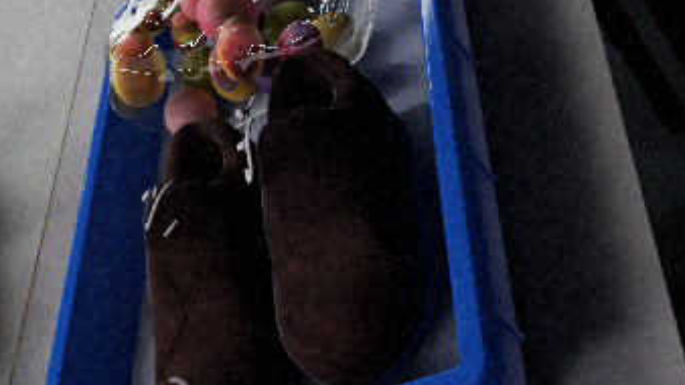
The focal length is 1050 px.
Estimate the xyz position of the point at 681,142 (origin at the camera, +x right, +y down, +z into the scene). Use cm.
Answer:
(45.2, -6.9, 145.1)

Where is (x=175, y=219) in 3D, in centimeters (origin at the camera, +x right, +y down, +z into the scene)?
(-8.0, 1.3, 49.8)

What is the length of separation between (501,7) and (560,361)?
22.7cm

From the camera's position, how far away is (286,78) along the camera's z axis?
530mm

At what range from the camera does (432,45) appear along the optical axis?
51.6 cm

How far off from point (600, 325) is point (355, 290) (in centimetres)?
10.4

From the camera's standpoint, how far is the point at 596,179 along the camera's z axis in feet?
1.645

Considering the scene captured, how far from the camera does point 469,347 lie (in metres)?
0.409

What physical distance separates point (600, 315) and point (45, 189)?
450mm

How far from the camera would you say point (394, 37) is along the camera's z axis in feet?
1.963

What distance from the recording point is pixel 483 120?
1.842ft

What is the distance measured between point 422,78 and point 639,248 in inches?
6.06

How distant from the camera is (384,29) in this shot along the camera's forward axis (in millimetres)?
608

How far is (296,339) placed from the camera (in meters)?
0.465
